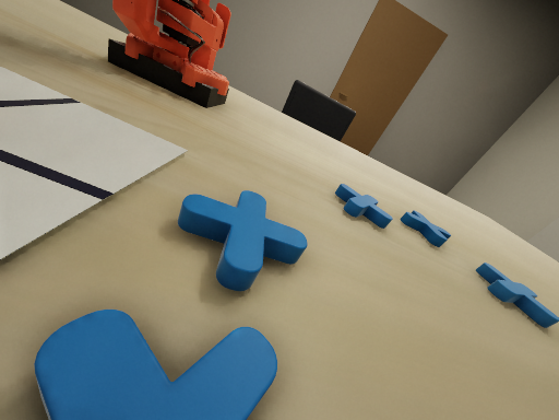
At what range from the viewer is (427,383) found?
6.5 cm

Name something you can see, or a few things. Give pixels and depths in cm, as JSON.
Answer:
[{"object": "blue cross", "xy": [268, 236], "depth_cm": 7.4}]

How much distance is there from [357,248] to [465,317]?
60 millimetres

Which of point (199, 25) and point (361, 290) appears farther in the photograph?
point (199, 25)

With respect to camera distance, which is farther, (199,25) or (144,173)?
(199,25)

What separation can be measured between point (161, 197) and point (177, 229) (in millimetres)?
18

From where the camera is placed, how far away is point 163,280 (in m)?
0.056

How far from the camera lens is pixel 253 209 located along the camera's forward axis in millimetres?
85

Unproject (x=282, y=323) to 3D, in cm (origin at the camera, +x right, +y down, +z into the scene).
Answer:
(0.1, 3.2, 6.1)

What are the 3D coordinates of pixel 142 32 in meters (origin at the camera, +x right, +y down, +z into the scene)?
(-0.116, -0.150, 0.182)

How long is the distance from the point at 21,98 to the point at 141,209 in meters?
0.080

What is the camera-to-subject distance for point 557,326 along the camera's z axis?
5.92 inches

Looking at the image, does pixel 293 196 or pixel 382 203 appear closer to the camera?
pixel 293 196

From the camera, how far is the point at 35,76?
119 mm

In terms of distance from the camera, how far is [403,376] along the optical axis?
0.063 metres

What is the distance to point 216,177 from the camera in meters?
0.114

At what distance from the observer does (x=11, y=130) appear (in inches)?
2.87

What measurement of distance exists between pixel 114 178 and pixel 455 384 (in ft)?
0.437
